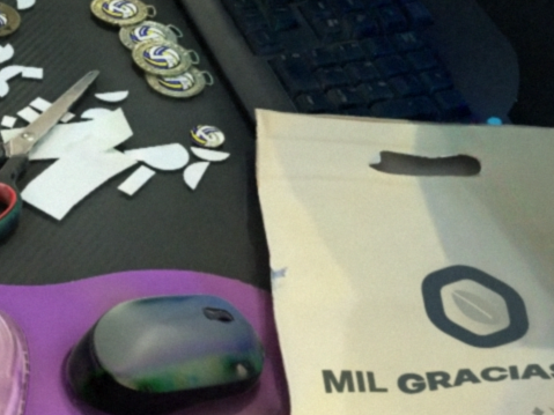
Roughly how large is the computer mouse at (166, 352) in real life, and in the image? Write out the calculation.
Actual size ~ 9.2 cm
Edge pixels: (68, 377), (255, 330)
Size in pixels = sqrt((255 - 68)**2 + (377 - 330)**2) = 193 px
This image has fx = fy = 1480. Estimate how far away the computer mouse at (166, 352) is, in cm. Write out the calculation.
Distance = focal length * actual size / size in pixels = 1480 * 9.2 / 193 = 70.5 cm
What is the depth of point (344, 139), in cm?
79.8
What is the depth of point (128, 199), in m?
0.78
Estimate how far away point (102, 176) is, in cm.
78.9
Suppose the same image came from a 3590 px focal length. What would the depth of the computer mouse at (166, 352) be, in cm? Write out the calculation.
Distance = focal length * actual size / size in pixels = 3590 * 9.2 / 193 = 171.1 cm
